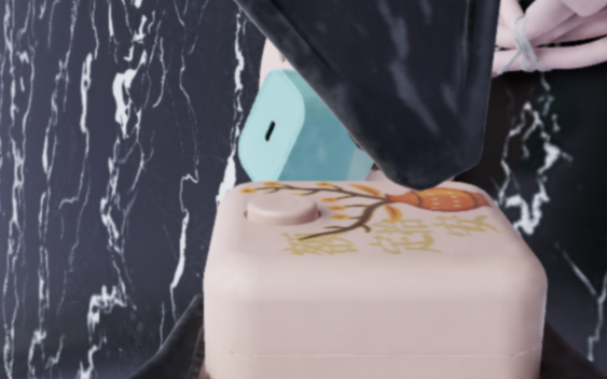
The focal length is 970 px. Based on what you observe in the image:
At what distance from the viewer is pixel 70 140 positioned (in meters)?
0.654

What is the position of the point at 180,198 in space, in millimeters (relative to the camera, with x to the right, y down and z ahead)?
(-68, 5, 538)

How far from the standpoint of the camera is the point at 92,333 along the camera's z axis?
25.40 inches

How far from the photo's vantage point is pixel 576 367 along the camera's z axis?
0.168m

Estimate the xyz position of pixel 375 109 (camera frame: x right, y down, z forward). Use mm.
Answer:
(9, -11, 128)

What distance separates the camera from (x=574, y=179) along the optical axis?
32.5 centimetres

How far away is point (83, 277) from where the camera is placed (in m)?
0.651

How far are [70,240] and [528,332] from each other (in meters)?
0.543

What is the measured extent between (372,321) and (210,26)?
0.367 m

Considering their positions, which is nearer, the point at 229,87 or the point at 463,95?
the point at 463,95

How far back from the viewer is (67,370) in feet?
2.242

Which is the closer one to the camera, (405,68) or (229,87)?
(405,68)

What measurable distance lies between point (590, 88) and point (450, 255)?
0.588ft

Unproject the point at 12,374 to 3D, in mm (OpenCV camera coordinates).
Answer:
(-236, 150, 776)

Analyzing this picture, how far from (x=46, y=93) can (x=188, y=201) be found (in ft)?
0.673

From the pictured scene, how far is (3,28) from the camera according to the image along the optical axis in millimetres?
743

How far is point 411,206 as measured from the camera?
0.186m

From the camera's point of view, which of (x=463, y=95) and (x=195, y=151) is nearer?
(x=463, y=95)

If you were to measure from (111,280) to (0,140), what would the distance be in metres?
0.212

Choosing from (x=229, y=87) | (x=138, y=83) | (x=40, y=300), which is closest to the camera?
(x=229, y=87)

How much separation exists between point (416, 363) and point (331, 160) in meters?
0.192

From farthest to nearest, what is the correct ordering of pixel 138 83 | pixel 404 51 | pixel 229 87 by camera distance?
1. pixel 138 83
2. pixel 229 87
3. pixel 404 51

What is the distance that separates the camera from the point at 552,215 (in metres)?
0.333
